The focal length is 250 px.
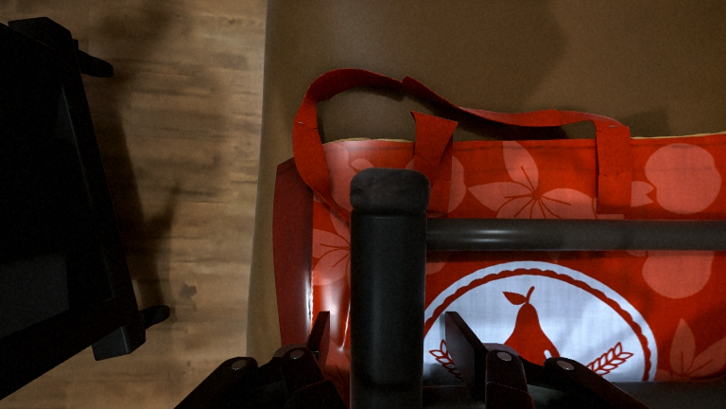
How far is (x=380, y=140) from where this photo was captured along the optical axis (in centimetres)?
15.9

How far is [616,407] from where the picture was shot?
0.068 m

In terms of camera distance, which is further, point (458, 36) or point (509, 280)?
point (458, 36)

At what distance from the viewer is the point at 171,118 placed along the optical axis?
604 millimetres

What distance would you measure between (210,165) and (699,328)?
767 mm

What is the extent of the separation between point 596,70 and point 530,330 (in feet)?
0.670

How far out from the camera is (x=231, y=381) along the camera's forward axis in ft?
0.257

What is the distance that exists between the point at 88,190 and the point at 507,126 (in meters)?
0.699

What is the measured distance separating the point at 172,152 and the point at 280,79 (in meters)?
0.577

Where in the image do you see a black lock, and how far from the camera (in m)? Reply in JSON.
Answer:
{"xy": [395, 262], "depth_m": 0.118}

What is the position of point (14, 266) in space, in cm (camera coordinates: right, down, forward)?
(-63.8, 11.3, 45.6)

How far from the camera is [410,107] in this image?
0.564 ft

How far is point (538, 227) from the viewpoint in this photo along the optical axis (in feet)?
0.430

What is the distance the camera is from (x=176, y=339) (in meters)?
0.630

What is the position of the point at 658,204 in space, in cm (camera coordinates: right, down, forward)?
(18.0, 0.0, 15.2)

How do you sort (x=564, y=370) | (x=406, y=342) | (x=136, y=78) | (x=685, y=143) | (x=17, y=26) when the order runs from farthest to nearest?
(x=136, y=78) → (x=17, y=26) → (x=685, y=143) → (x=406, y=342) → (x=564, y=370)

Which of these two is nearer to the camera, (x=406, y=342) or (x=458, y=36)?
(x=406, y=342)

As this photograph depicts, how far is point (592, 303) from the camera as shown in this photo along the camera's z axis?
6.07 inches
